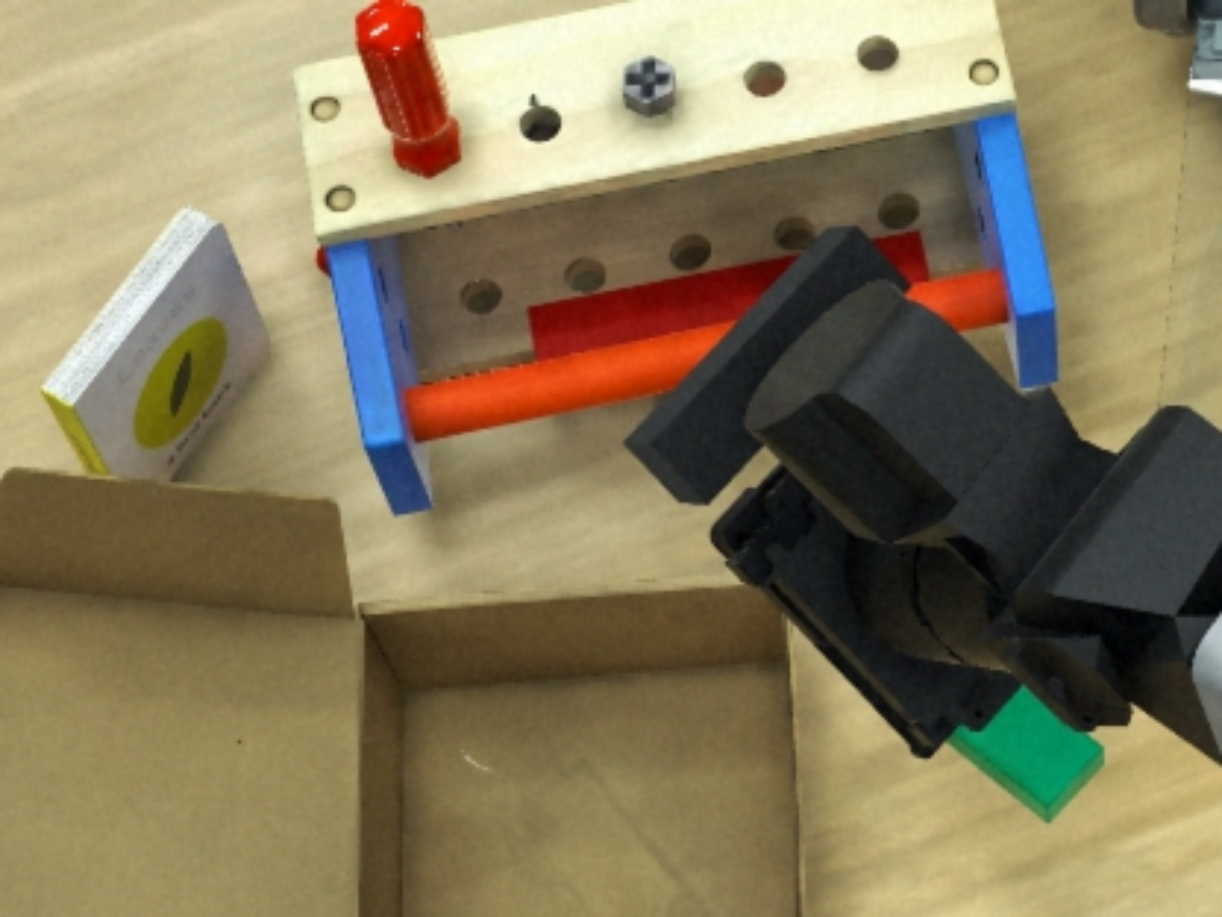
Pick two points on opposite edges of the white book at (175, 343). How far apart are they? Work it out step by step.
Real size ≈ 9.1 cm
Opposite edges: (82, 462), (238, 264)
Apparent size = √((238 - 82)² + (462 - 264)²) = 252 px
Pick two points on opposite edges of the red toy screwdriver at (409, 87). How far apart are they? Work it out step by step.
Real size ≈ 2.5 cm
Opposite edges: (374, 99), (443, 77)
Apparent size = √((443 - 374)² + (99 - 77)²) = 72 px
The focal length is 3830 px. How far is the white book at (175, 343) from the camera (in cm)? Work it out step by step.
Distance = focal length · real size / apparent size = 3830 · 9.1 / 252 = 138.3 cm
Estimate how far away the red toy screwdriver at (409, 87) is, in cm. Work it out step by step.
Distance = focal length · real size / apparent size = 3830 · 2.5 / 72 = 133.0 cm
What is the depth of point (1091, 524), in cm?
100.7
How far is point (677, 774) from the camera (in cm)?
136.2
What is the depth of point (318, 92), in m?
1.350
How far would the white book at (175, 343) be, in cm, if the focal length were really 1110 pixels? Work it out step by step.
Distance = focal length · real size / apparent size = 1110 · 9.1 / 252 = 40.1 cm
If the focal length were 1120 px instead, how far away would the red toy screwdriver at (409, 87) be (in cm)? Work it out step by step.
Distance = focal length · real size / apparent size = 1120 · 2.5 / 72 = 38.9 cm
